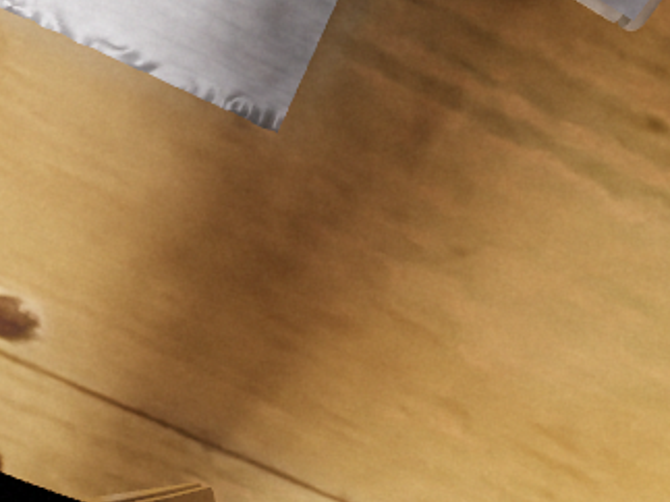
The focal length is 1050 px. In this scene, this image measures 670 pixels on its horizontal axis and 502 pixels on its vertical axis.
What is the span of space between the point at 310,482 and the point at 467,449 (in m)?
0.03

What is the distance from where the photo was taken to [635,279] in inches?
6.49

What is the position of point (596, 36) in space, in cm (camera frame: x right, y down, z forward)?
(3.7, -3.0, 14.4)

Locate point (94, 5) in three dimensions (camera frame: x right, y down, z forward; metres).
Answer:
(-0.033, -0.034, 0.151)

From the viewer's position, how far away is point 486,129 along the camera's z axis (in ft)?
0.51

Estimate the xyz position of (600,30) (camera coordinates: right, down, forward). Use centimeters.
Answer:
(3.7, -3.1, 14.4)

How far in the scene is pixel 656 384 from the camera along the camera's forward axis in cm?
17.6

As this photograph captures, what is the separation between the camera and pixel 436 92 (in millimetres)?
152

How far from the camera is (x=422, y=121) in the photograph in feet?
0.51

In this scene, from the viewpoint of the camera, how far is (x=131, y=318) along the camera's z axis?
0.18 metres

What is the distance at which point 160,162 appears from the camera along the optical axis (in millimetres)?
163

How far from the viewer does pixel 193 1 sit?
14.9 cm

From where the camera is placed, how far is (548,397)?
0.18m

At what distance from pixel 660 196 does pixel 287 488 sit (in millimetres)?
88
